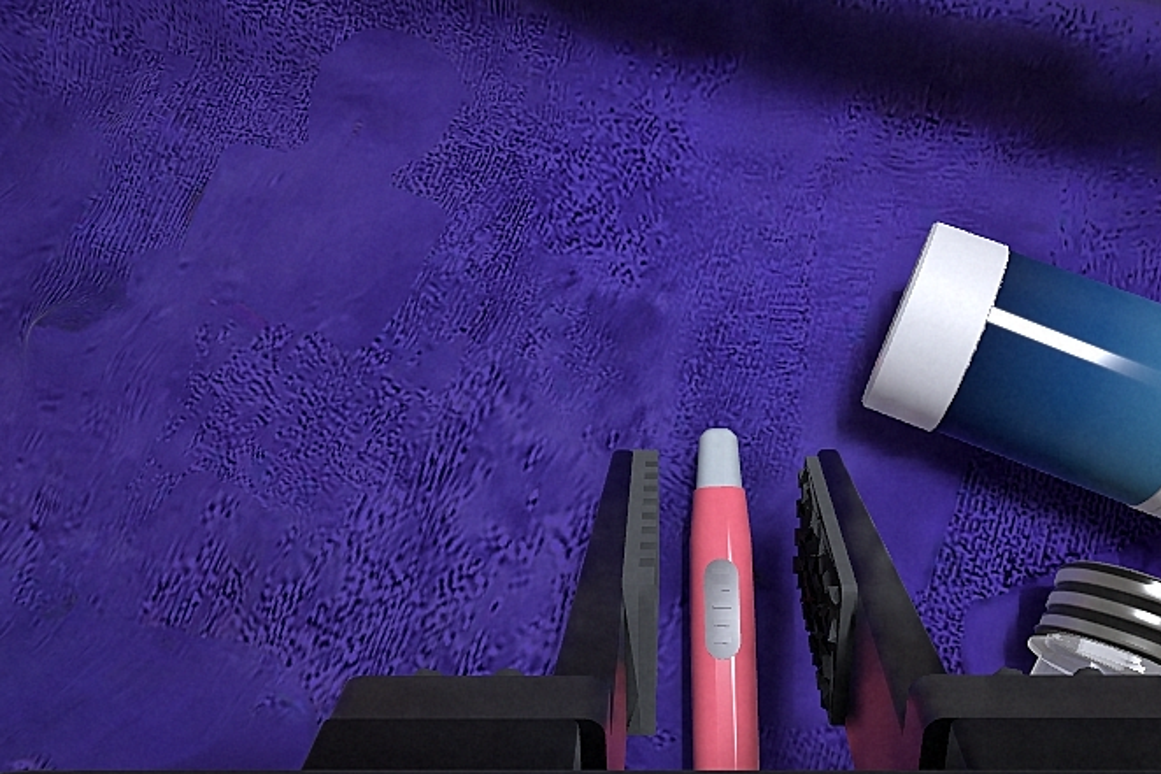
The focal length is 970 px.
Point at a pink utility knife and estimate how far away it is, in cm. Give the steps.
Position in the image: (728, 527)
Endpoints: (689, 600), (754, 598)
Apparent span = sqrt((754 - 689)**2 + (600 - 598)**2) = 65 px
Physical span ~ 1.2 cm
Distance from the camera = focal length * physical span / apparent span = 970 * 1.2 / 65 = 17.9 cm
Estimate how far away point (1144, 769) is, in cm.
8.3
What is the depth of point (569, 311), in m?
0.206
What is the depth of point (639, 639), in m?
0.124
